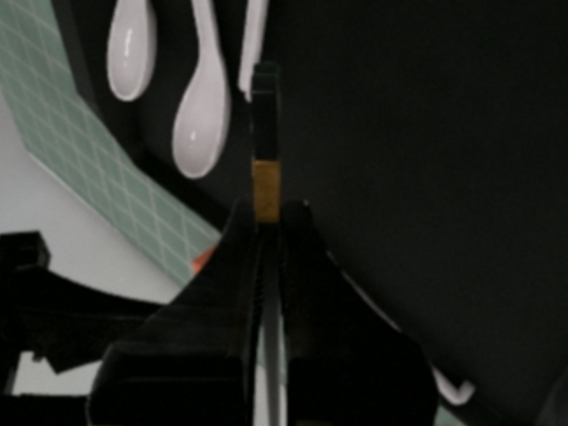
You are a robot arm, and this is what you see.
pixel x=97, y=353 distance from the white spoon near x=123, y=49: 0.21 meters
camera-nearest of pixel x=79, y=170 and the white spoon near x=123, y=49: the white spoon near x=123, y=49
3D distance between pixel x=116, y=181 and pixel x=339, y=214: 0.32 meters
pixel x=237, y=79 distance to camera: 0.33 meters
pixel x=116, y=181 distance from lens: 0.58 meters
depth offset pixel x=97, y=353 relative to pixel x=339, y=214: -0.09 meters
